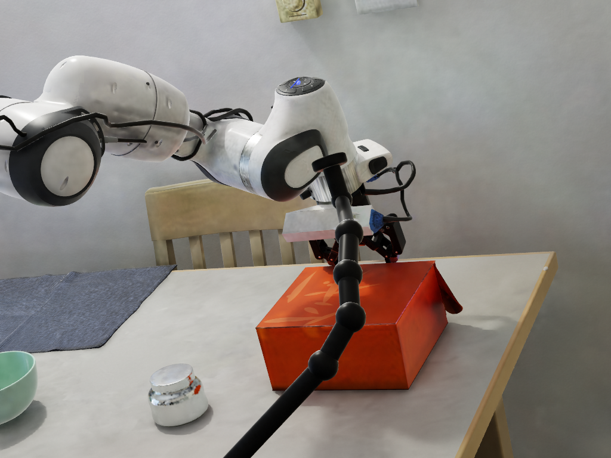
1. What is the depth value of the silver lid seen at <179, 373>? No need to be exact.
1.8 m
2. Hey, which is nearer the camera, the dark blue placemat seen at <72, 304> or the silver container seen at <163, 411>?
The silver container
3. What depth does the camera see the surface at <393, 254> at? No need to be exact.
1.8 m
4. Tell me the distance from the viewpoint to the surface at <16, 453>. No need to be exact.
1.8 m
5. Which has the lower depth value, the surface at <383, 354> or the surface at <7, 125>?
The surface at <7, 125>
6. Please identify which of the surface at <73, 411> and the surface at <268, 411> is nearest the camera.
The surface at <268, 411>
